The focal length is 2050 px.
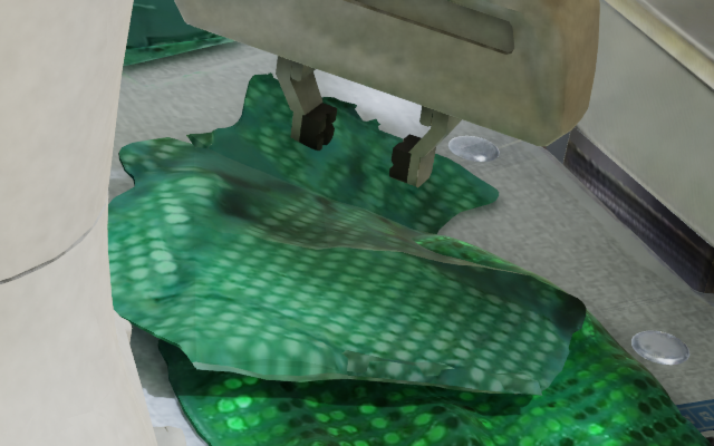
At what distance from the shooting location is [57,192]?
0.422 metres

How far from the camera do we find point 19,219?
0.416 m

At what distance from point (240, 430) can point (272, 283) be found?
0.067 m

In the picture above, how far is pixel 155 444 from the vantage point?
0.482 m

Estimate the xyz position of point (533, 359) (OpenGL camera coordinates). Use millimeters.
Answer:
(72, -55, -828)

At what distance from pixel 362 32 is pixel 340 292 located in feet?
0.465

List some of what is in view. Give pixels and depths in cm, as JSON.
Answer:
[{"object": "green patterned fabric", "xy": [247, 241], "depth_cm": 85.9}]

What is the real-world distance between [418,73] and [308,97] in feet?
0.245

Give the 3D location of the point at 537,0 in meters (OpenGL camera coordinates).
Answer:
(0.076, 0.094, -0.865)

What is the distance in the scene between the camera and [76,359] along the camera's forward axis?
0.445 m

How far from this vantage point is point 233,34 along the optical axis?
95.3 centimetres

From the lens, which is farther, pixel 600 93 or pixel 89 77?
pixel 600 93

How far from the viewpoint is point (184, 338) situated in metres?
0.798

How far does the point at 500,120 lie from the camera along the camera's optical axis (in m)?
0.904

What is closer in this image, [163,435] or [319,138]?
[163,435]

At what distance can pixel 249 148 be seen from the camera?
3.127 ft

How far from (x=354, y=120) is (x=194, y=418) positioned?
0.250 meters

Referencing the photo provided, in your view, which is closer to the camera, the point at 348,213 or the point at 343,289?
the point at 343,289
